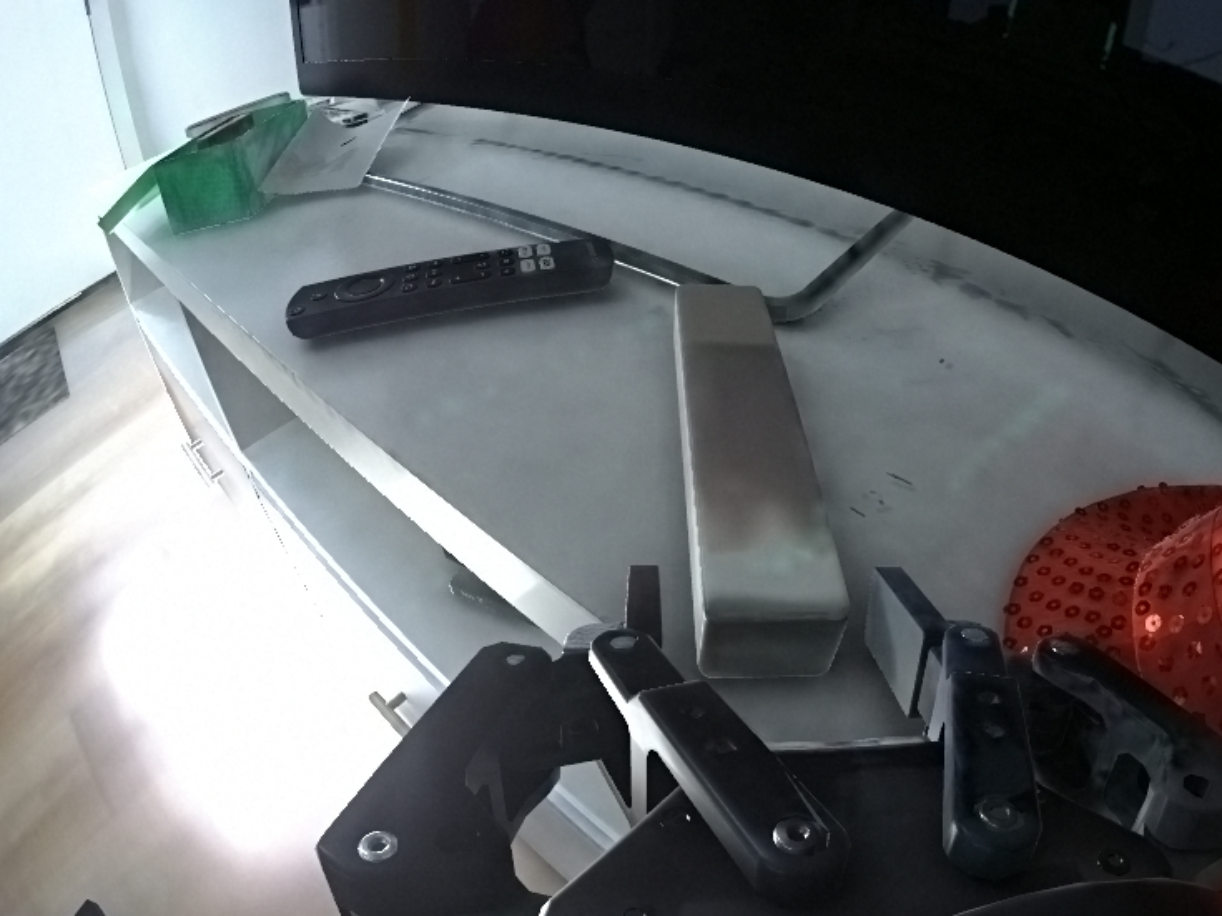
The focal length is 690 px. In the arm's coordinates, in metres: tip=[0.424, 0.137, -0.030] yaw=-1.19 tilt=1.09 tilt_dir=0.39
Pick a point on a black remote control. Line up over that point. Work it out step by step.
Black remote control: pixel (586, 273)
Going straight down, the gripper lands at: (759, 620)
Gap right in the image ≈ -0.061 m
Gap up in the image ≈ 0.174 m
Image right, in the arm's axes = (cos(yaw), sin(yaw)) = (cos(-1.19), sin(-1.19)) = (0.372, -0.928)
Image up, in the arm's axes = (-sin(yaw), cos(yaw)) = (0.928, 0.372)
Move = gap right × image right + gap up × image up = -0.061 × (0.372, -0.928) + 0.174 × (0.928, 0.372) = (0.139, 0.121) m
Target = tip + move = (0.424, 0.137) + (0.139, 0.121) = (0.563, 0.258) m
Length of the move = √(0.139² + 0.121²) = 0.184 m
Lined up before moving (within 0.02 m)? 0.184 ≥ 0.02, so no
